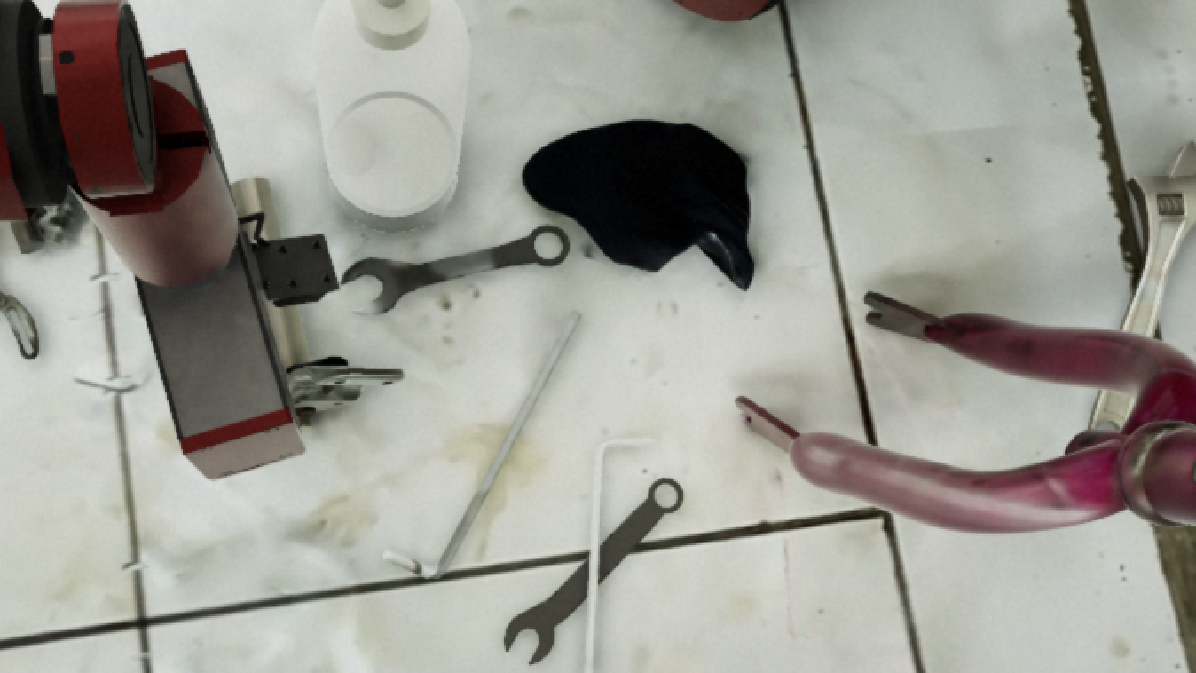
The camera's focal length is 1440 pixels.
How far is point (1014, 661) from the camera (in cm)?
79.8
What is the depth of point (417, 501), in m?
0.779
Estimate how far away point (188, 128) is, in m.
0.462
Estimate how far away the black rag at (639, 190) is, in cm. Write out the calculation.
Physical size ~ 13.1 cm
Endpoints: (523, 167), (750, 213)
Size in pixels = sqrt((750 - 523)**2 + (213 - 167)**2) = 232 px
Depth = focal length * physical size / size in pixels = 1440 * 13.1 / 232 = 81.3 cm
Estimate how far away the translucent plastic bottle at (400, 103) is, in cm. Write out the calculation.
Physical size ~ 6.9 cm
Endpoints: (318, 103), (464, 103)
Size in pixels = 464 - 318 = 146 px
Depth = focal length * physical size / size in pixels = 1440 * 6.9 / 146 = 68.1 cm
